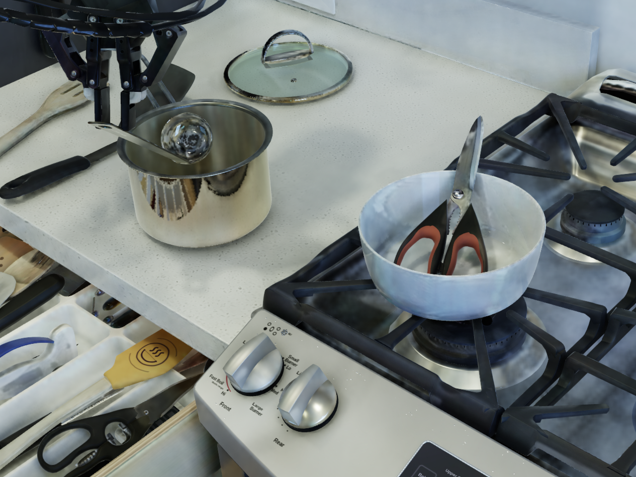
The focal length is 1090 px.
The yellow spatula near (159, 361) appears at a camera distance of 1.22 m.
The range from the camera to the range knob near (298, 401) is 0.95 m.
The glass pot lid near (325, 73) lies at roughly 1.50 m from the camera.
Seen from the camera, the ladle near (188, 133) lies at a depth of 1.26 m.
